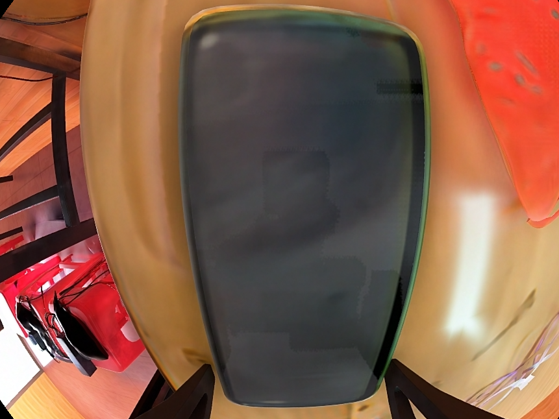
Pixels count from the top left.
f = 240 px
depth of the phone located at (x=317, y=242)
Answer in a sentence. -> The camera is 68 millimetres from the phone located at (x=317, y=242).
In this picture, how far from the camera is the power bank located at (x=82, y=366)? Tell me briefly. -> 456 millimetres or so.
Determine whether the spot at (x=56, y=261) is positioned farther from the camera than the black drawstring bag located at (x=74, y=325). -> yes
whether the spot at (x=528, y=128) is farther from the viewer than the spot at (x=226, y=366) -> no
What's the camera depth reading for the spot at (x=279, y=255)? Tell me briefly. -> Around 69 millimetres.
